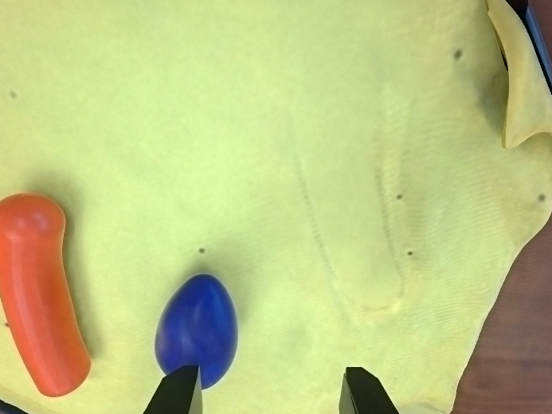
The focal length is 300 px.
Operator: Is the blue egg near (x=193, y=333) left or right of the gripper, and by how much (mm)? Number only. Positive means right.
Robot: -30
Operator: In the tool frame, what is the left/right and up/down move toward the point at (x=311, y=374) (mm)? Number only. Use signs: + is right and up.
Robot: [27, -60]
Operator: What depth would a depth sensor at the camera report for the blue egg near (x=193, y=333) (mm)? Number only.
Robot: 120
